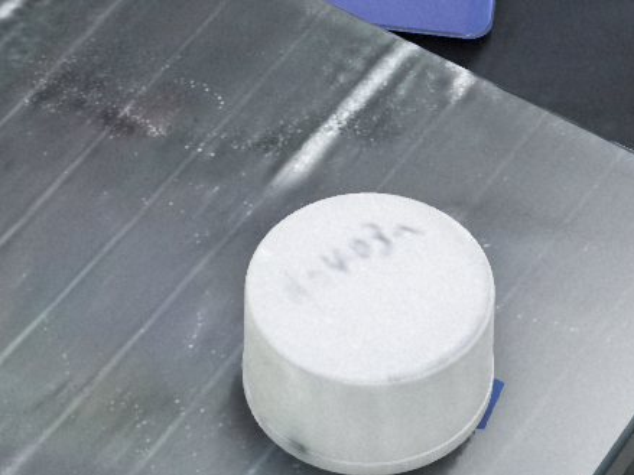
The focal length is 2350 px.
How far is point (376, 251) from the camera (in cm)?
36.9
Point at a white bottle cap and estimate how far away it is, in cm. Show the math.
Position in the image: (400, 306)
Endpoints: (244, 332), (493, 337)
Size in the image = √((493 − 244)² + (337 − 332)²) = 249 px
Physical size ≈ 3.8 cm
Distance from the camera = focal length × physical size ÷ size in the image = 2350 × 3.8 ÷ 249 = 35.9 cm
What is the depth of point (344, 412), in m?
0.36
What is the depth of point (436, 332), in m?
0.36
